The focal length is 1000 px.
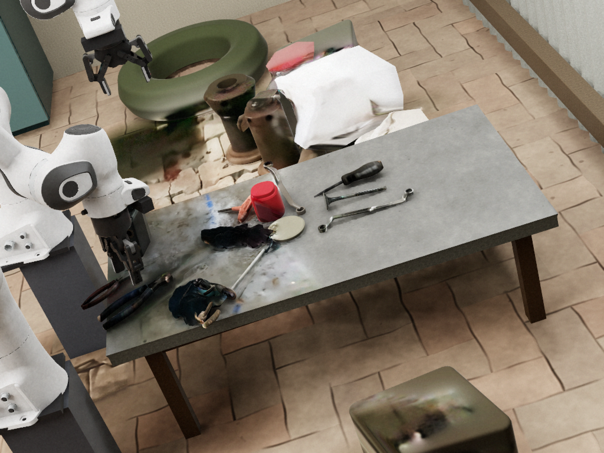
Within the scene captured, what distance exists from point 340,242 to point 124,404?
2.208 feet

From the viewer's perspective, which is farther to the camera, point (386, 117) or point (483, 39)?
point (483, 39)

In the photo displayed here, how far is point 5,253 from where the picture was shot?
2357mm

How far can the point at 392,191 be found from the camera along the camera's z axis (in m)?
2.174

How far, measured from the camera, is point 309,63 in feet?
9.839

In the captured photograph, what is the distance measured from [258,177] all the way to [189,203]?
0.175m

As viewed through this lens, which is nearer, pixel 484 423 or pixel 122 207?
pixel 484 423

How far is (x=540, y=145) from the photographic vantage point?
8.985ft

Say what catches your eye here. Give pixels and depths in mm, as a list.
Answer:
- dark handled screwdriver [370, 172]: 2212 mm
- big ring spanner [285, 195]: 2247 mm
- black cloth rag [258, 233]: 2156 mm
- steel ring spanner [395, 202]: 2125 mm
- white sack [343, 92]: 2937 mm

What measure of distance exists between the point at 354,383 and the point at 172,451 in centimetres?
41.8

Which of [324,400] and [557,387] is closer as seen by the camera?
[557,387]

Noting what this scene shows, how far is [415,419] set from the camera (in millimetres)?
1845

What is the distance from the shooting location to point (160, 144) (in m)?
3.413

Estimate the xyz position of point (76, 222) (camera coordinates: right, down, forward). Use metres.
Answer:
(-0.557, -0.011, 2.476)

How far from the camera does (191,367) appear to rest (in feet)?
7.781

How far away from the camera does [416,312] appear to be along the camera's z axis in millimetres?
2307

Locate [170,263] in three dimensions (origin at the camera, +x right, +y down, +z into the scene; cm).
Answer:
(-28.7, 8.1, 218.6)

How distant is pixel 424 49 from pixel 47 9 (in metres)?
1.675
